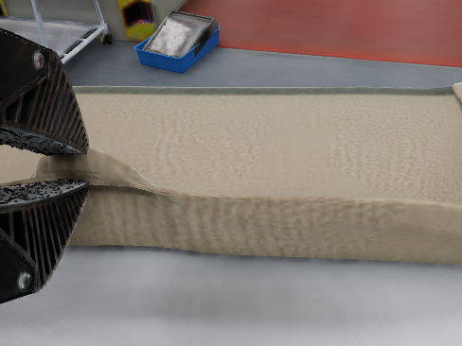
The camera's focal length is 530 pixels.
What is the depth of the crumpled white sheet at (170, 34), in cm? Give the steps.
Physical span ≈ 10.5 cm
Edge pixels: (162, 28), (184, 44)
Span in pixels = √((184 − 162)² + (44 − 28)²) = 27 px
Depth = focal length × physical span / span in pixels = 530 × 10.5 / 27 = 206.1 cm
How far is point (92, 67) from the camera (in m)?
2.011
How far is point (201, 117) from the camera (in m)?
0.307
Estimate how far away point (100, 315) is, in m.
0.209
